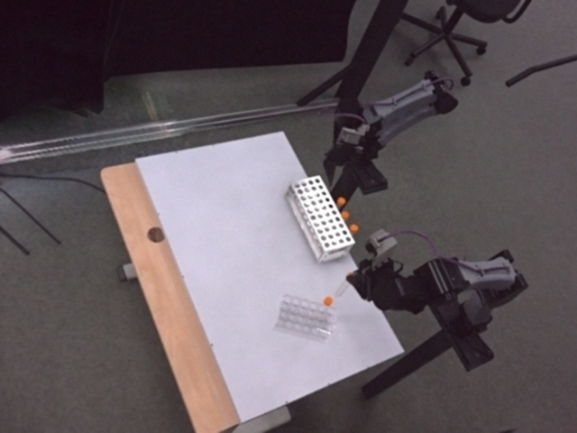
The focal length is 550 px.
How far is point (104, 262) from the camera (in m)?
2.146
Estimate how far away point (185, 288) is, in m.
1.470
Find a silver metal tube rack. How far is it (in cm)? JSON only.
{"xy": [314, 219], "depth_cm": 163.1}
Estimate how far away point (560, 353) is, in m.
2.495
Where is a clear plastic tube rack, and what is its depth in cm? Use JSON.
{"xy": [315, 327], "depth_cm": 141.5}
